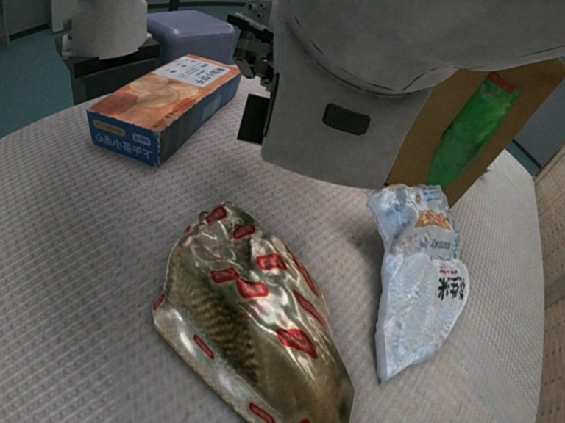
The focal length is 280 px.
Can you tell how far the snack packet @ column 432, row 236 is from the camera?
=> I'd estimate 0.267 meters.
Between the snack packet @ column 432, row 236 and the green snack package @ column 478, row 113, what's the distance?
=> approx 0.159 meters
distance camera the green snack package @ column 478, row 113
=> I'd say 0.264 meters.
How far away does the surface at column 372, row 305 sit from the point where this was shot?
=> Roughly 0.244 meters.
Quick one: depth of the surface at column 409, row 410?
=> Roughly 0.183 meters.
